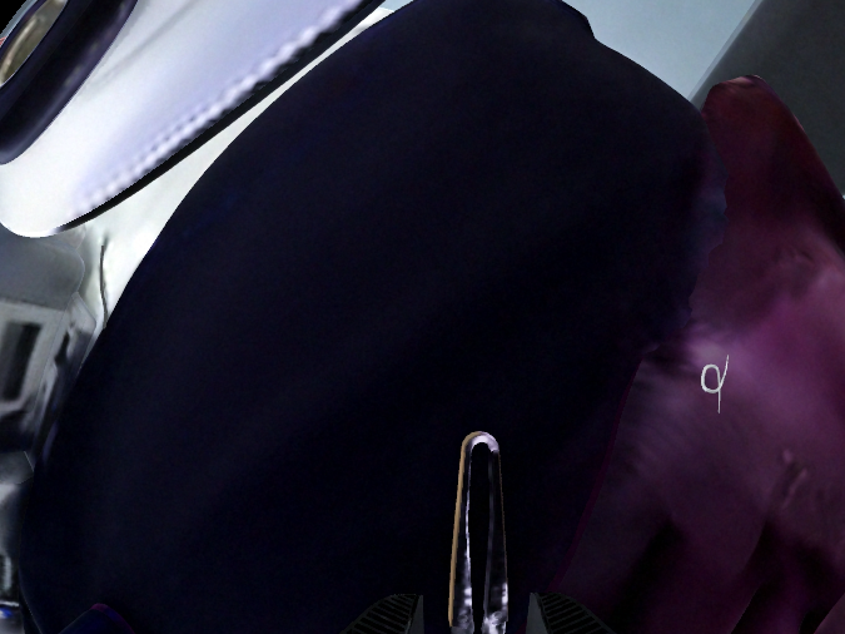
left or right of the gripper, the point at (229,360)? left
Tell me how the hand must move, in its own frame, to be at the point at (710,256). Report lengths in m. 0.093 right; 0.133 up; 0.018 forward
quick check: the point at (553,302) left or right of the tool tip right
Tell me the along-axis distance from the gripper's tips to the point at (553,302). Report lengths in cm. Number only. 1.6
